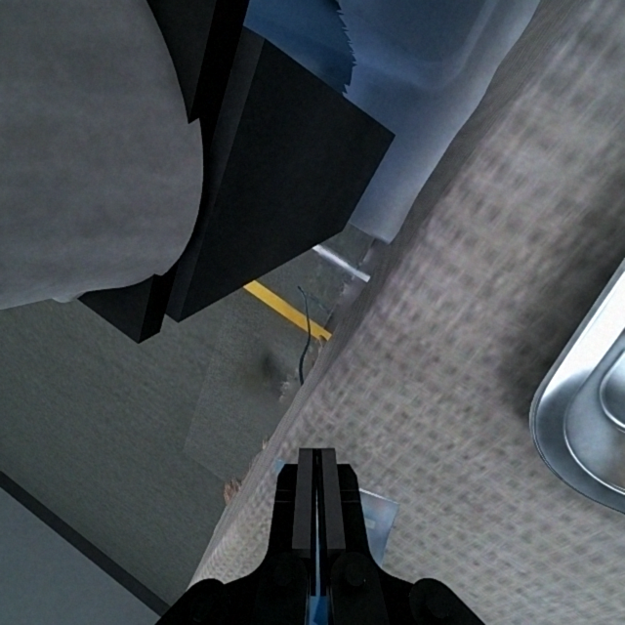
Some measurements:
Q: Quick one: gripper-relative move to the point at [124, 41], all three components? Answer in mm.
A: Left by 61 mm; up by 142 mm; forward by 41 mm
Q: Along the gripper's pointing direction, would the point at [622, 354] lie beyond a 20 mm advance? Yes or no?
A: No
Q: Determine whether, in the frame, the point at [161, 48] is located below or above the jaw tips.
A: Above
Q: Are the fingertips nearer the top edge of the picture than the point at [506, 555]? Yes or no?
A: Yes
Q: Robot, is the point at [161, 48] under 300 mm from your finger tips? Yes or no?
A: Yes
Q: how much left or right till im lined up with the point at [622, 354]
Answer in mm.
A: Right by 103 mm
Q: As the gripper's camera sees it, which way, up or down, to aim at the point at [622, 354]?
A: Up
